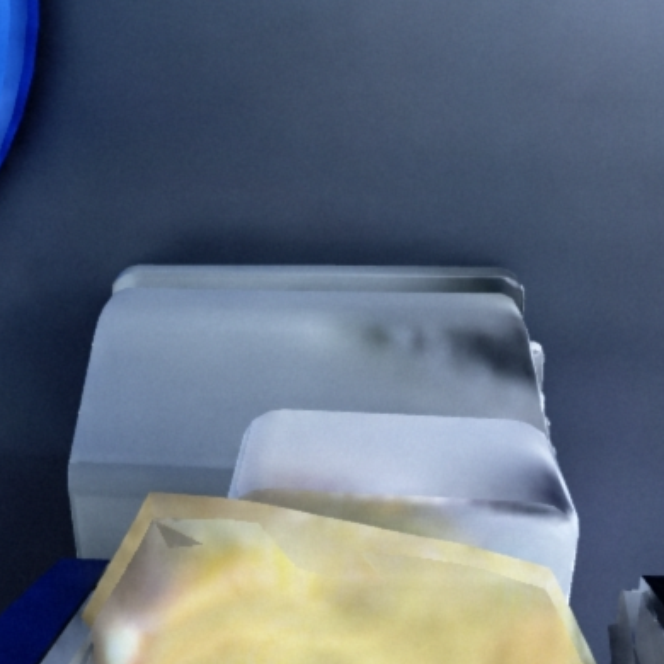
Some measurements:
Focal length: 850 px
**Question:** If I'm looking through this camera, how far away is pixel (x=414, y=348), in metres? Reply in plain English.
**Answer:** The depth is 0.115 metres.

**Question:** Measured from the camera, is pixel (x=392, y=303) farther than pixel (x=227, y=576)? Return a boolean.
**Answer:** true

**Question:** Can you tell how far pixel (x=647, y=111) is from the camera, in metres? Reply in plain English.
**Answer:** Somewhere near 0.125 metres.

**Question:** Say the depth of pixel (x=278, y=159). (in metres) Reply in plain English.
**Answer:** It's roughly 0.129 metres from the lens.

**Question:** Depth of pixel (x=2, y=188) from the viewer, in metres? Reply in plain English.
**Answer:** About 0.132 metres.

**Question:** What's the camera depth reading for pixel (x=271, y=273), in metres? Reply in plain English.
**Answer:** Depth: 0.131 metres.

